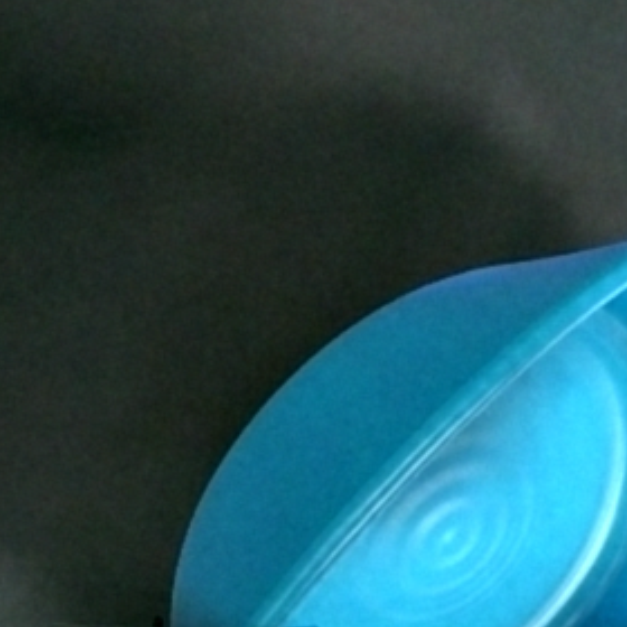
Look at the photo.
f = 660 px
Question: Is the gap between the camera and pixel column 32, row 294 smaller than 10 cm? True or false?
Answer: true

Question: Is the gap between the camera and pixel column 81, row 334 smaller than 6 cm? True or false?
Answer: false

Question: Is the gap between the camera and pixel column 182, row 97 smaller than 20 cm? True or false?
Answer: true

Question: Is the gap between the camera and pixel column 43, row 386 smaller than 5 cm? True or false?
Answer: false

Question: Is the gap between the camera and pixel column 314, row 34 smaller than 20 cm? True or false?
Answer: true

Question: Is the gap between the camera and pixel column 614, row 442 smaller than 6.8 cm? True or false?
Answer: false

